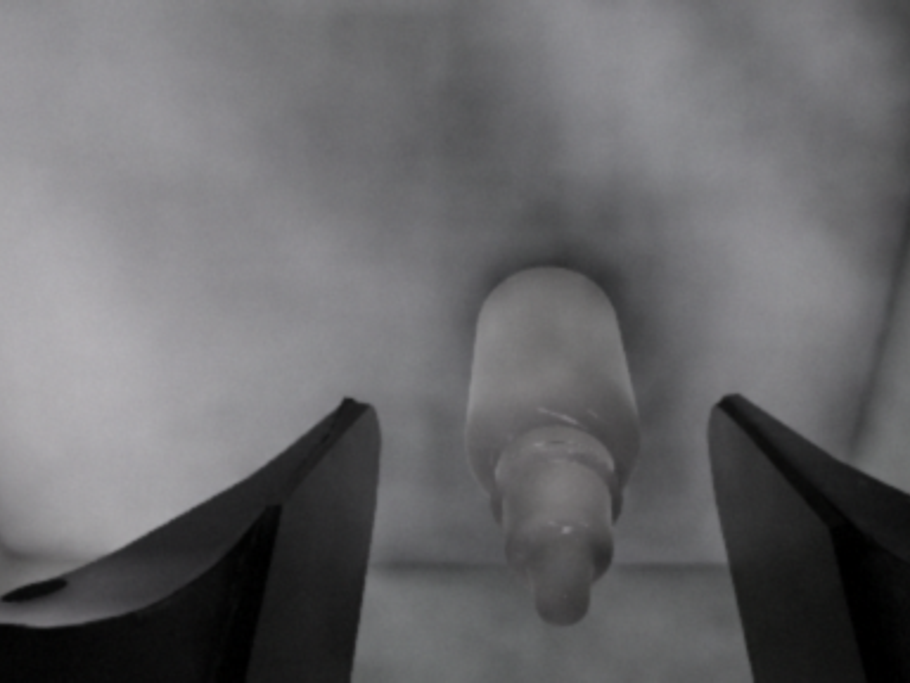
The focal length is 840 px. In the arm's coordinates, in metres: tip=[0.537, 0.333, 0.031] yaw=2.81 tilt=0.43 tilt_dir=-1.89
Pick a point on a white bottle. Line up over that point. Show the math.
White bottle: pixel (532, 321)
Going straight down, the gripper lands at: (536, 302)
Offset right in the image ≈ -0.002 m
Offset up in the image ≈ 0.008 m, ignoring height (the point only appears below the landing spot because of the viewpoint)
Image right, in the arm's axes = (cos(yaw), sin(yaw)) = (cos(2.81), sin(2.81)) = (-0.946, 0.326)
Image up, in the arm's axes = (-sin(yaw), cos(yaw)) = (-0.326, -0.946)
Move = offset right * image right + offset up * image up = -0.002 * (-0.946, 0.326) + 0.008 * (-0.326, -0.946) = (-0.001, -0.008) m
Target = tip + move = (0.537, 0.333) + (-0.001, -0.008) = (0.536, 0.325) m
Distance to move = sqrt((-0.001)^2 + (-0.008)^2) = 0.008 m
Lined up already (within 0.02 m)? 0.008 < 0.02, so yes
